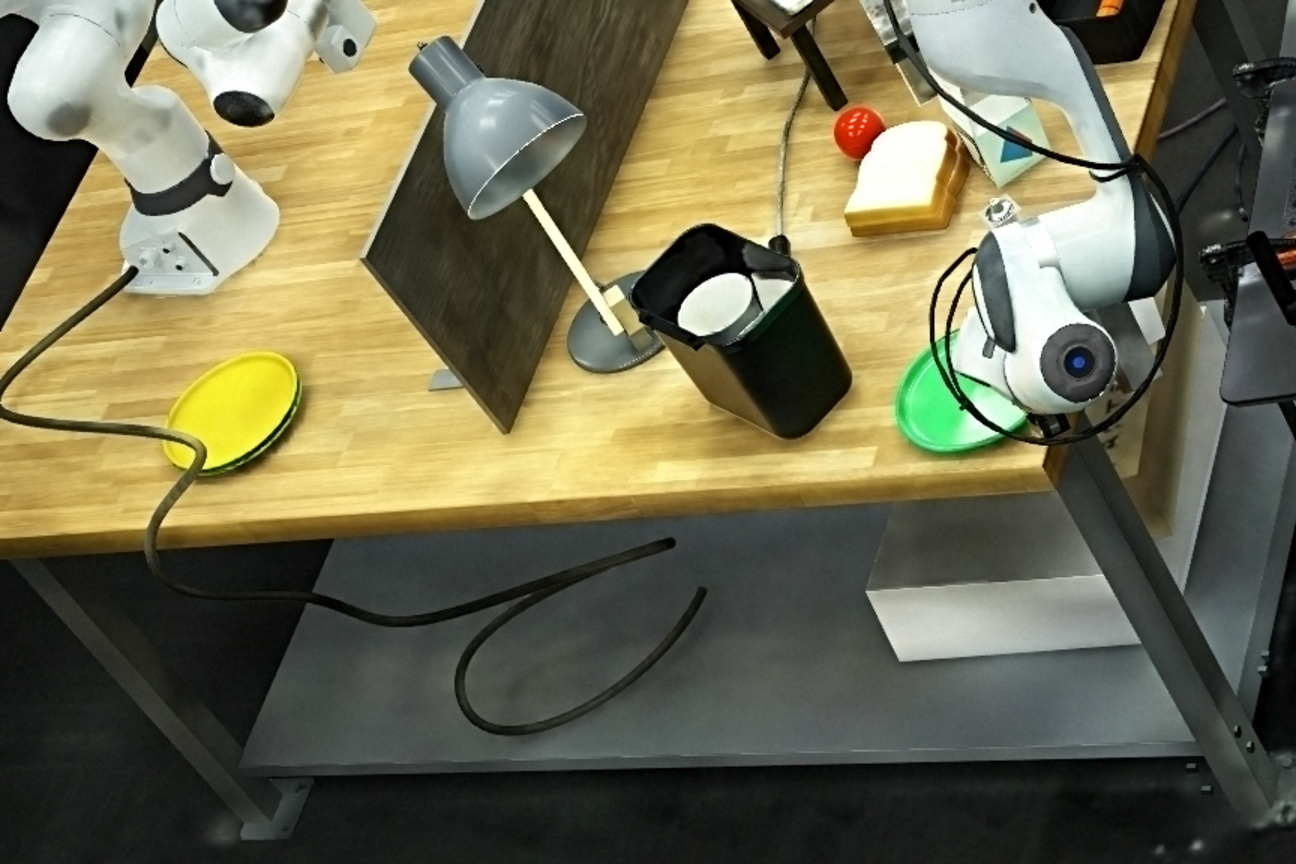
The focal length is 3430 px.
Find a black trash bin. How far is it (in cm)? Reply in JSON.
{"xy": [783, 392], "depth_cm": 350.5}
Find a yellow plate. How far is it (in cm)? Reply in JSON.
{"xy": [206, 408], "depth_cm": 400.4}
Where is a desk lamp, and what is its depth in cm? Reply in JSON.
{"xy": [495, 168], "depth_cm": 333.9}
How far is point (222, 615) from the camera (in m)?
4.946
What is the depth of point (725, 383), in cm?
354.0
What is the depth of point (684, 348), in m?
3.545
